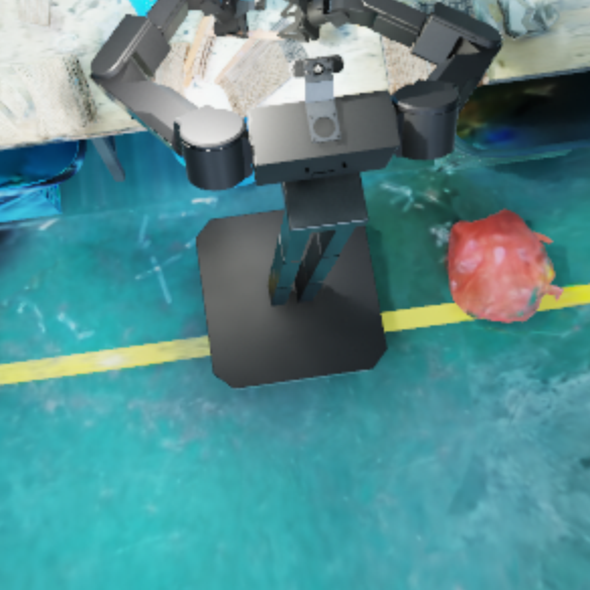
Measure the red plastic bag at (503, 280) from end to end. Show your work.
Physical size ≈ 38.9 cm
Edge pixels: (491, 216), (512, 320)
Apparent size = √((512 − 491)² + (320 − 216)²) = 106 px
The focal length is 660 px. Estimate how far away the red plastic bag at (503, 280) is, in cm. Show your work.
Depth = focal length × physical size / apparent size = 660 × 38.9 / 106 = 242.2 cm
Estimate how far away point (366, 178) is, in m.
2.640
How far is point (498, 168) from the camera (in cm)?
264.5
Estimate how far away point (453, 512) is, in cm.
240.9
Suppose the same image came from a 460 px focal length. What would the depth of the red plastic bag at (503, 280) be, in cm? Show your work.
Depth = focal length × physical size / apparent size = 460 × 38.9 / 106 = 168.8 cm
